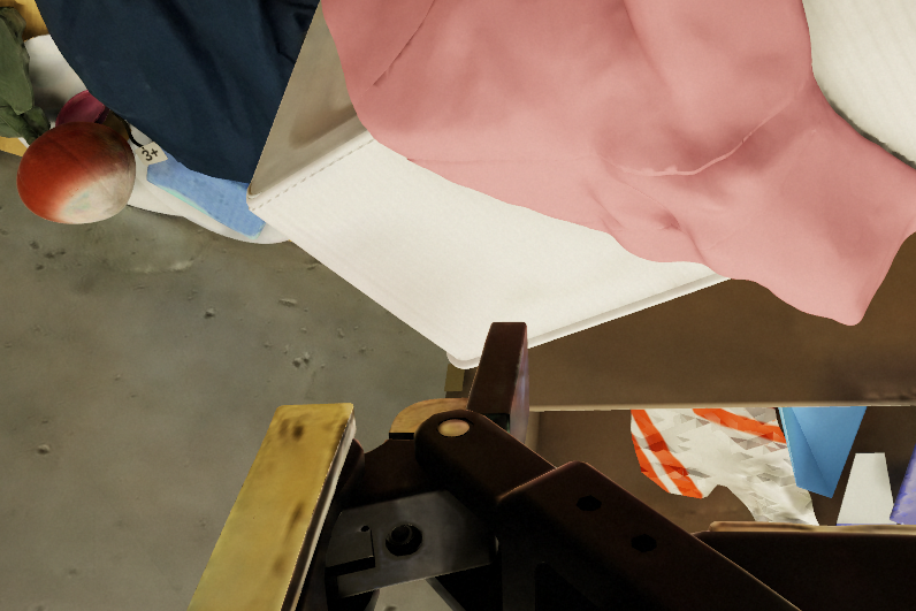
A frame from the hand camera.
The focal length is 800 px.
**Question:** tool tip to the spot at (566, 102), in tool frame
**Answer:** left: 39 mm / up: 29 mm / forward: 135 mm

**Question:** The spot at (850, 329): how far in front of the fingers, along the direction the hand points?
**Answer:** around 378 mm

**Question:** Check whether the spot at (825, 380) lies right of the TCP.
**Answer:** yes

**Question:** How far must the jaws travel forward to reach the level of the spot at (825, 380)?
**Answer:** around 345 mm

**Question:** On which side, left or right, of the fingers is the spot at (850, 329)?
**Answer:** right

